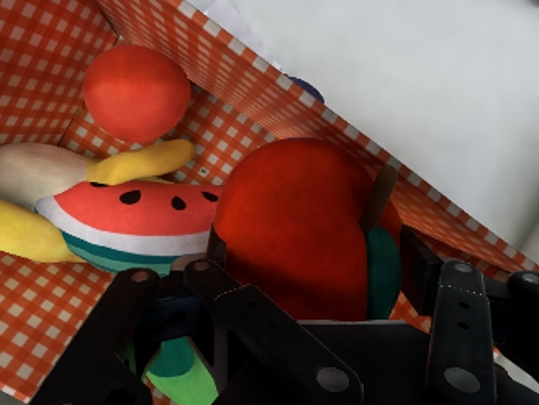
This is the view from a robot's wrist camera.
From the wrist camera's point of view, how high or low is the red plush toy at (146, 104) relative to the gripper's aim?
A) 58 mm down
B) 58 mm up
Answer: B
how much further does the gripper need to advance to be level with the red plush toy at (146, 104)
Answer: 19 mm
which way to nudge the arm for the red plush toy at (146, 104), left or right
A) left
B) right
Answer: A
